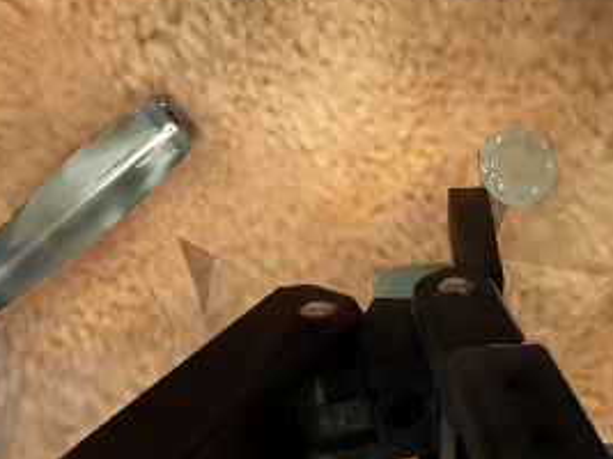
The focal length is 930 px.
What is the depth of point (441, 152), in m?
0.22
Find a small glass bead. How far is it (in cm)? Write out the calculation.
Position in the image: (513, 175)
Endpoints: (517, 126), (517, 203)
Size in pixels = 203 - 126 = 77 px
Physical size ≈ 1.8 cm
Depth = focal length × physical size / size in pixels = 930 × 1.8 / 77 = 21.7 cm
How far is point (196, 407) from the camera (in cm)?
9.7
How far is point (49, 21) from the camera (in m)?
0.20
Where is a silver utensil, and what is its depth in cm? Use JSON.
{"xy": [30, 242], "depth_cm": 21.8}
